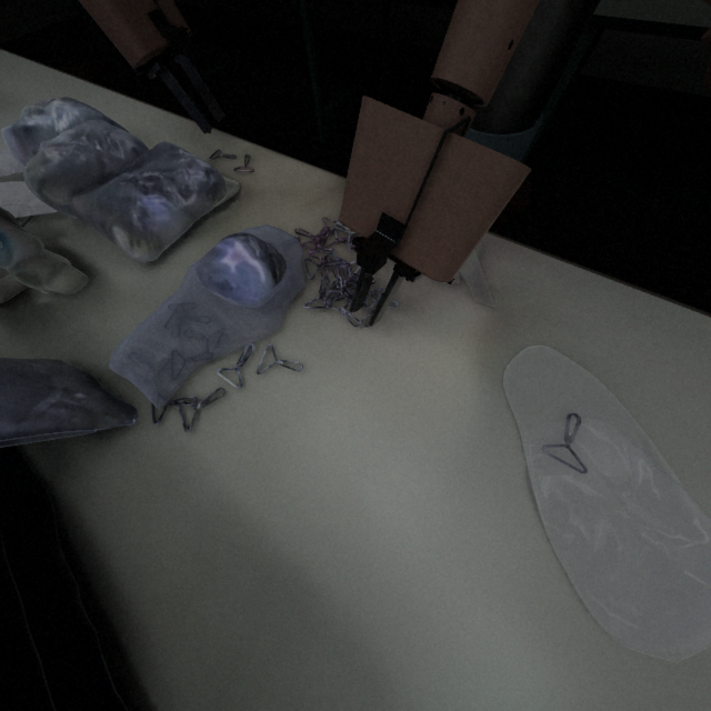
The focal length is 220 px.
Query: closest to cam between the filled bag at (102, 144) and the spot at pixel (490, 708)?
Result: the spot at pixel (490, 708)
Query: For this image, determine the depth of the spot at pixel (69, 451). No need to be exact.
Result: 28cm
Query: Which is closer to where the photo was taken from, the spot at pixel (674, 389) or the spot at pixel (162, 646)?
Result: the spot at pixel (162, 646)
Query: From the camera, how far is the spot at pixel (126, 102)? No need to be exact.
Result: 66cm
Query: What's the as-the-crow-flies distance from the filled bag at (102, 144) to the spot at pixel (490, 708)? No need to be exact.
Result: 91cm
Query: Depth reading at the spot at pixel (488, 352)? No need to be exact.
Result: 31cm
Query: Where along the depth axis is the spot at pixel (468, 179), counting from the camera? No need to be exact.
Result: 16cm
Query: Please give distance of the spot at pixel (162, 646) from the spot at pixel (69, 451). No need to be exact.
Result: 25cm
